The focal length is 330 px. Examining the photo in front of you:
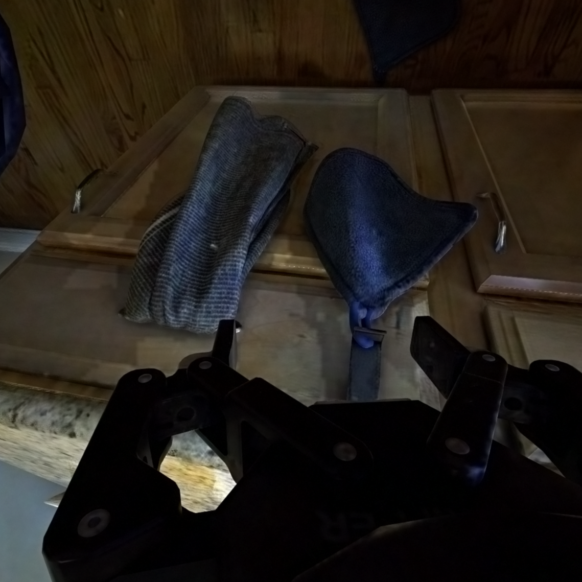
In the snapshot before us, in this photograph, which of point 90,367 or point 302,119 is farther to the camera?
point 302,119

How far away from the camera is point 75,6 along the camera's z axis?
82.2 cm

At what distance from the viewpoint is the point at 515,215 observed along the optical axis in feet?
1.394

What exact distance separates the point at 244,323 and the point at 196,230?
0.104 metres

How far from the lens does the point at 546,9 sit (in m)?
0.694

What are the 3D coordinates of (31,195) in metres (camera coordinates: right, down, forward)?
(-1.057, -0.386, 1.324)

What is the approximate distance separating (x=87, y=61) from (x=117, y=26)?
0.148 metres

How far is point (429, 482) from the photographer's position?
73mm

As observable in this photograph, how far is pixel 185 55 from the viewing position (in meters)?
0.862

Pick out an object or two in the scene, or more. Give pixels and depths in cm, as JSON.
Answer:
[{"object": "grey striped towel", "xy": [238, 145], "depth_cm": 41.7}, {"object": "pot holder", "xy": [393, 31], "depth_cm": 74.9}]

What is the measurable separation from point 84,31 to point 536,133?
1078 millimetres

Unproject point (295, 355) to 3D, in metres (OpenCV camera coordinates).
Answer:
(0.003, 0.057, 0.290)

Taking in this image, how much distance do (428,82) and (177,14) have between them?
2.064 feet

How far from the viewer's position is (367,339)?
0.269 meters

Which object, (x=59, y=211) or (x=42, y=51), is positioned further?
(x=59, y=211)

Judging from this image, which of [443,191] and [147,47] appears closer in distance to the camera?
[443,191]

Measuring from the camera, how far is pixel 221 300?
0.292m

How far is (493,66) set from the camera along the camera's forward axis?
2.546 ft
